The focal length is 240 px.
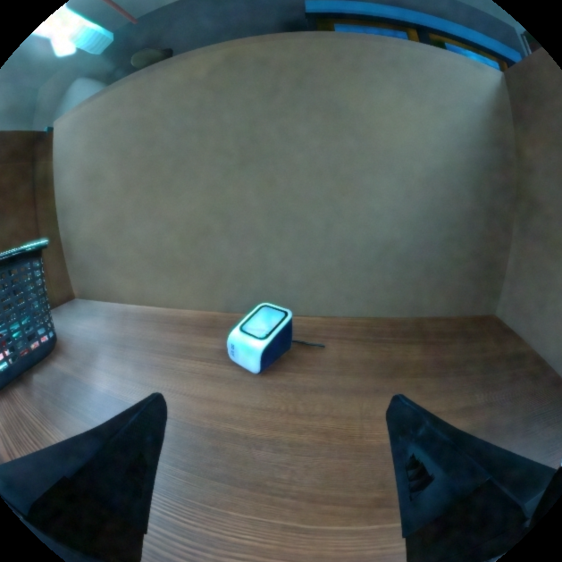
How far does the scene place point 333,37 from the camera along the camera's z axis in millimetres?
382

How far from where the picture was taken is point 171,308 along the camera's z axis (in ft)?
2.308

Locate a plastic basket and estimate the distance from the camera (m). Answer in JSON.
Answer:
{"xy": [33, 358], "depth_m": 0.340}

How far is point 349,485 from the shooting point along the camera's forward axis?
0.668 ft

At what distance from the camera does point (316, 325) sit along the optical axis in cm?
59.1

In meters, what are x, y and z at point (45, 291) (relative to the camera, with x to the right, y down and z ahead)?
(-0.576, 0.025, 0.394)

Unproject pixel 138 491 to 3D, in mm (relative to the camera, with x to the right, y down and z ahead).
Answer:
(-55, 81, 57)

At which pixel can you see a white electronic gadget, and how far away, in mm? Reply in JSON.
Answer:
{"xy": [271, 335], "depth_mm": 422}

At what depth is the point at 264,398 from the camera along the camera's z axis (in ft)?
1.184

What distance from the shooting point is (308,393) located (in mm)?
368

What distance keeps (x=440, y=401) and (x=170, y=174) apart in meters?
0.787

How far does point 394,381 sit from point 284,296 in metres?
0.353

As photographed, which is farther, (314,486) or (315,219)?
(315,219)

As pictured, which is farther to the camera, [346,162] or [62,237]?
[62,237]

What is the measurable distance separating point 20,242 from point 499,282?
162.7cm

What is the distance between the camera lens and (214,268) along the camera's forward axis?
0.639m

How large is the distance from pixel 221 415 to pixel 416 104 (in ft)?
2.514

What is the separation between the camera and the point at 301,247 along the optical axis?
58.5cm
